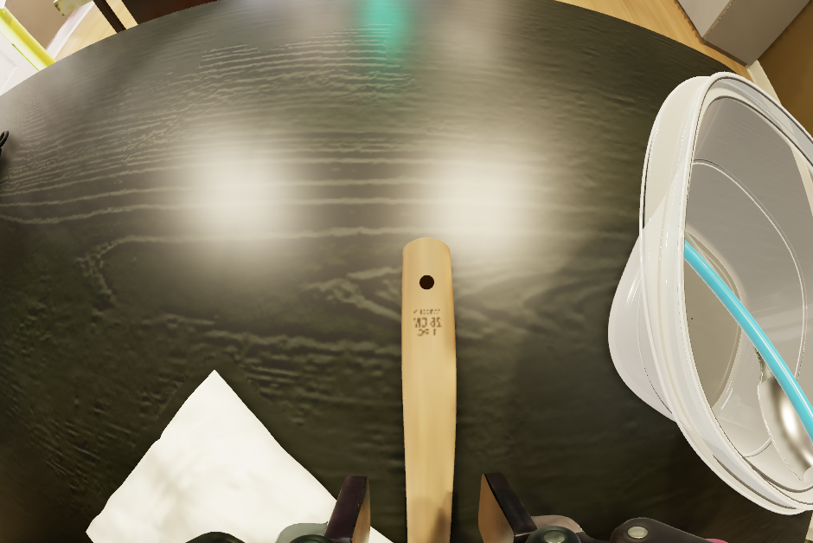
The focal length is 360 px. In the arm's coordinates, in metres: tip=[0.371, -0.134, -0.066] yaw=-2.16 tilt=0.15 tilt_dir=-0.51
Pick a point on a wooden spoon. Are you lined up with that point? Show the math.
Wooden spoon: at (418, 333)
Spot straight below the gripper: (420, 472)
Error right in the image ≈ -0.001 m
Error up in the image ≈ 0.058 m
Image right, in the arm's axes = (cos(yaw), sin(yaw)) = (cos(-2.16), sin(-2.16)) = (-0.556, -0.831)
Image up, in the arm's axes = (-sin(yaw), cos(yaw)) = (0.831, -0.556)
Move = error right × image right + error up × image up = -0.001 × (-0.556, -0.831) + 0.058 × (0.831, -0.556) = (0.049, -0.031) m
New position = tip + move = (0.371, -0.134) + (0.049, -0.031) = (0.420, -0.165) m
Distance to move = √(0.049² + (-0.031)²) = 0.058 m
Lined up (within 0.02 m)? 0.058 ≥ 0.02, so no
